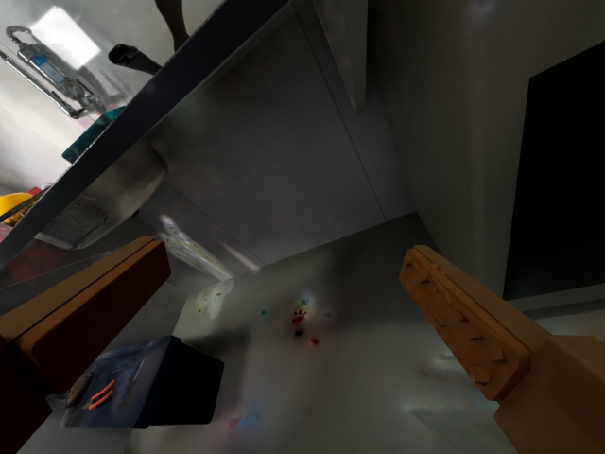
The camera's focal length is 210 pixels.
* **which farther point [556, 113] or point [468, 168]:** Point [468, 168]
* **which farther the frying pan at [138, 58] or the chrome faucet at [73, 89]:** The chrome faucet
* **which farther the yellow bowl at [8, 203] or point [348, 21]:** The yellow bowl at [8, 203]
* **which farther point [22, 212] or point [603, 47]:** Point [22, 212]
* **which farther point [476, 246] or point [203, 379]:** Point [203, 379]
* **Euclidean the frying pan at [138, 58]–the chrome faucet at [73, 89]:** 55.3 centimeters
